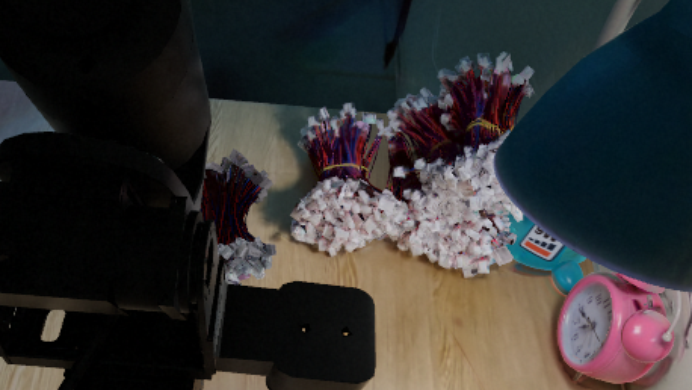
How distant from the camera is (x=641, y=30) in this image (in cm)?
29.6

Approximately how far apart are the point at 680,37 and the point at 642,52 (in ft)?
0.046

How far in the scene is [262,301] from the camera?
1.020ft

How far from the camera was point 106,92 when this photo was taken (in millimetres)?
243

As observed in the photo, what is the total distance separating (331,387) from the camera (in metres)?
0.305

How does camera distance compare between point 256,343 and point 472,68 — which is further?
point 472,68

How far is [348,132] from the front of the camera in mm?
629

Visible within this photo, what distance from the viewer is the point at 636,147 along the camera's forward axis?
279 mm

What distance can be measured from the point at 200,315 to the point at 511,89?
1.303ft

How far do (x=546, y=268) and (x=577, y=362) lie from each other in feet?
0.356

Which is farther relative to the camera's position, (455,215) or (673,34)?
(455,215)

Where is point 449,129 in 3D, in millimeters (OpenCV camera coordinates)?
(91, -58, 609)

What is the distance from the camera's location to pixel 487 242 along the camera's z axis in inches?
23.24

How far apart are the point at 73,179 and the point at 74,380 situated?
0.335 feet

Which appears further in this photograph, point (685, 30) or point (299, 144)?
point (299, 144)

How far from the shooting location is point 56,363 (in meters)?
0.297

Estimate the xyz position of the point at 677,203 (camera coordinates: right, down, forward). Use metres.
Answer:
(0.131, 0.003, 0.277)
